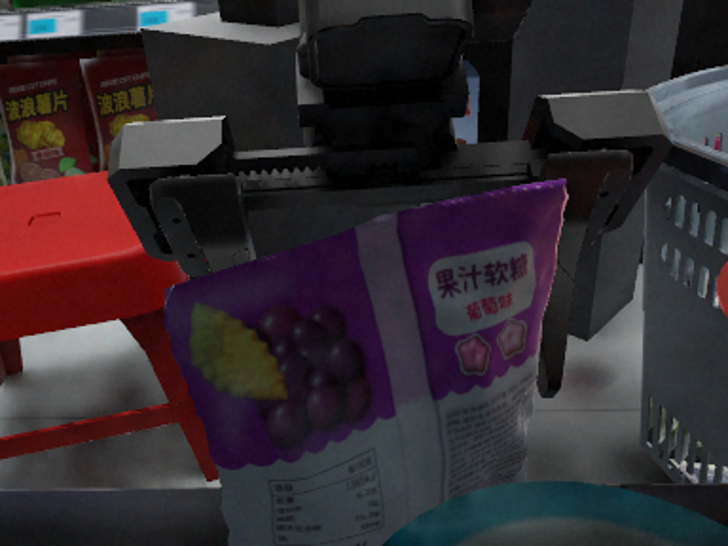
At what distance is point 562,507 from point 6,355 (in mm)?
946

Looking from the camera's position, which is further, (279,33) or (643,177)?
(279,33)

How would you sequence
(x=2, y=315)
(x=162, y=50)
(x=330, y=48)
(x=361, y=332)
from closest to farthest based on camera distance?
(x=361, y=332)
(x=330, y=48)
(x=162, y=50)
(x=2, y=315)

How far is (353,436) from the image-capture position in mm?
159

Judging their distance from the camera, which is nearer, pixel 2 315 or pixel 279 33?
pixel 279 33

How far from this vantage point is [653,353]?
2.083 ft

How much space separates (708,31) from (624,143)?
1.258 m

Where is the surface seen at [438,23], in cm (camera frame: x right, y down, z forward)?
(2.0, -6.8, 18.9)

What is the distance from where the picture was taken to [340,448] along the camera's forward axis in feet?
0.518

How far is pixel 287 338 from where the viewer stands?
150 mm

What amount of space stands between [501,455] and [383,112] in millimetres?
119

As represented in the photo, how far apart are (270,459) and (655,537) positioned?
3.06 inches

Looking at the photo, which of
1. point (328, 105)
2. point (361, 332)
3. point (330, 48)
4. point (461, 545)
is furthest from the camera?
point (328, 105)

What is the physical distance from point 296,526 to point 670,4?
32.53 inches

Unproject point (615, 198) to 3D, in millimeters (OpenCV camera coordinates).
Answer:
(85, -26, 239)

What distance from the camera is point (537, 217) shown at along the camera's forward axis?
173 millimetres

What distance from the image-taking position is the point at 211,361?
143mm

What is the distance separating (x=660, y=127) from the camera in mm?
226

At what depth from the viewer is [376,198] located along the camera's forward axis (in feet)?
0.825

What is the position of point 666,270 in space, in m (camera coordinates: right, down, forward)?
(0.251, -0.002, 0.585)

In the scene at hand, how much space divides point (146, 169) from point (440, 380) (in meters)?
0.119

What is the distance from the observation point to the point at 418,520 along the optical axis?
131 mm

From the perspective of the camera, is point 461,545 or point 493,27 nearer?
point 461,545
